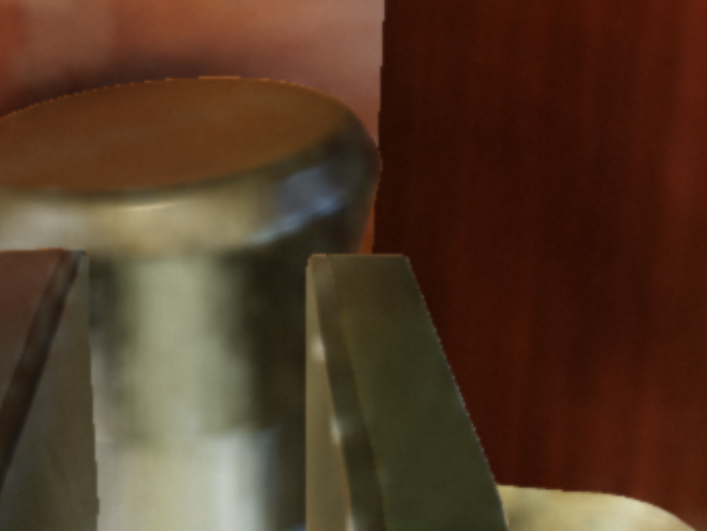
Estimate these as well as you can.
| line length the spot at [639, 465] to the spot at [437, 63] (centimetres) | 4 |
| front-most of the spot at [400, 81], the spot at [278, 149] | spot at [278, 149] |
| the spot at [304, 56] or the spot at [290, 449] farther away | spot at [304, 56] |
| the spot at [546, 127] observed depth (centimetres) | 11 |
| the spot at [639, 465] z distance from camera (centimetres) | 11 |
